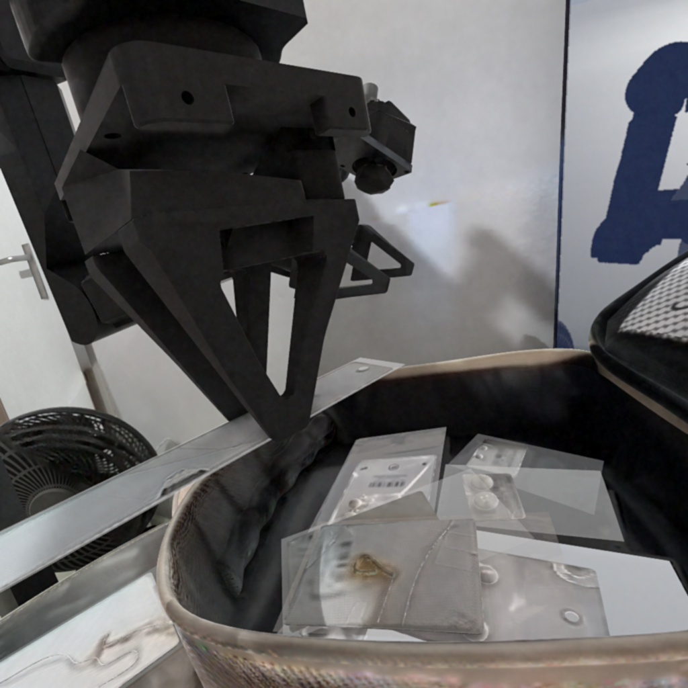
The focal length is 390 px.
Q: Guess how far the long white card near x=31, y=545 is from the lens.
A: around 100 millimetres
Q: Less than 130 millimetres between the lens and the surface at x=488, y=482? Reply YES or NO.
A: NO
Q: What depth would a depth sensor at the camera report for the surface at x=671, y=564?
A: around 169 millimetres
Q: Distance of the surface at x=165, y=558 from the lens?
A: around 142 millimetres
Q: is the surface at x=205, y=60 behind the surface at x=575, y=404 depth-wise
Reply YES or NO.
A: NO
